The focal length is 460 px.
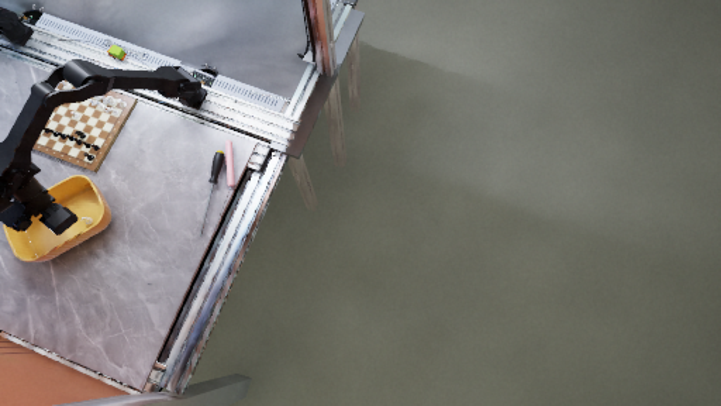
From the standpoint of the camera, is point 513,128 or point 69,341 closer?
point 69,341

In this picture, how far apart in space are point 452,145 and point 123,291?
1487 millimetres

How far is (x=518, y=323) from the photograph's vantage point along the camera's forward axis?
190.2 cm

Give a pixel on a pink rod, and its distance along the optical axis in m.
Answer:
(230,151), 1.300 m

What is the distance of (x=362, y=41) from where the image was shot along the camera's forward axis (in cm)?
231.6

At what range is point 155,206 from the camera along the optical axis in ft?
4.176

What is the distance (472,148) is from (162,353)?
5.034 ft

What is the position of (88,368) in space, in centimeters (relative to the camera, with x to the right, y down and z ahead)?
(-68.8, 41.8, 116.8)

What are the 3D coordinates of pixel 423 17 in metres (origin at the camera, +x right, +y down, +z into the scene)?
(0.319, -0.942, 2.354)

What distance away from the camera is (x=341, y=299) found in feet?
6.364

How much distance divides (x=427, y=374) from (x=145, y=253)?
1.177 m

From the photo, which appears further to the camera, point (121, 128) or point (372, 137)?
point (372, 137)

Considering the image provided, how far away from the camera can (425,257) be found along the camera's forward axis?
1.989 metres

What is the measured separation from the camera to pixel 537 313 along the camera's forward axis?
75.32 inches

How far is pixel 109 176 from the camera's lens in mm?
1301

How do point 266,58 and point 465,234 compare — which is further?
point 465,234

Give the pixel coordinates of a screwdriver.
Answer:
(216,168)

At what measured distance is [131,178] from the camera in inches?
51.12

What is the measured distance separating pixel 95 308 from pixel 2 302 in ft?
0.806
